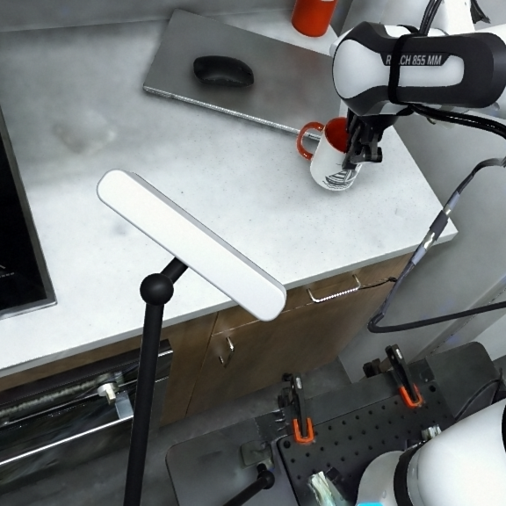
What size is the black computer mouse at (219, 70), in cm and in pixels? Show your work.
Physical size ≈ 10.9 cm
Opposite edges: (194, 69), (252, 73)
Size in the image = sqrt((252 - 194)^2 + (73 - 69)^2) = 58 px
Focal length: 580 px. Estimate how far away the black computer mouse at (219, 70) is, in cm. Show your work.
Distance = focal length * physical size / size in the image = 580 * 10.9 / 58 = 109.0 cm
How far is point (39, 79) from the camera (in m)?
1.003
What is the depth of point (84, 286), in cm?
84.0
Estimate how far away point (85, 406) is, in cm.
102.2
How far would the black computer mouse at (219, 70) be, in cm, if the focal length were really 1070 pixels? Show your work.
Distance = focal length * physical size / size in the image = 1070 * 10.9 / 58 = 201.1 cm
